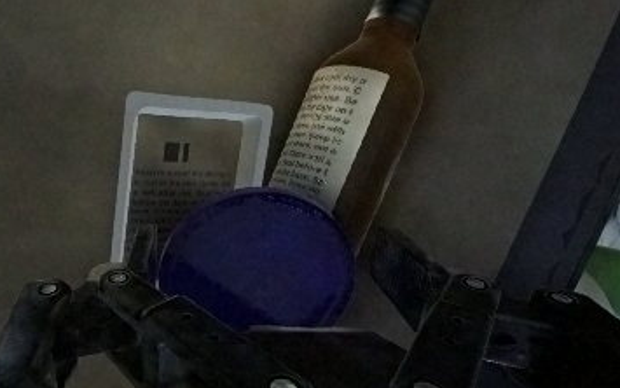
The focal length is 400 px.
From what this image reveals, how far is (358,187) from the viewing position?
0.191 metres

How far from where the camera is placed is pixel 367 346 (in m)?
0.100

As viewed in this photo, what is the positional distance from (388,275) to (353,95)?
0.078 metres

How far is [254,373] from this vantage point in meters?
0.074

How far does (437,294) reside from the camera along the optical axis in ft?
0.457

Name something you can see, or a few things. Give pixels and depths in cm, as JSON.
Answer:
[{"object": "brown sauce bottle", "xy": [381, 91], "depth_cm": 19.3}]

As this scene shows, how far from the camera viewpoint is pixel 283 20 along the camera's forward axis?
0.687 ft

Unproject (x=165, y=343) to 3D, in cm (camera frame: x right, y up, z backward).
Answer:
(-3.3, -3.4, -8.2)

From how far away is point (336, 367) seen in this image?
3.55 inches

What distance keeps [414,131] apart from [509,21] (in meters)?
0.057

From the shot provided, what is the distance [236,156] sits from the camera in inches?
7.95

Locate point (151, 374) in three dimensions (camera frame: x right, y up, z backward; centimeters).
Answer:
(-4.0, -4.5, -8.9)

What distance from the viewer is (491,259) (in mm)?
185
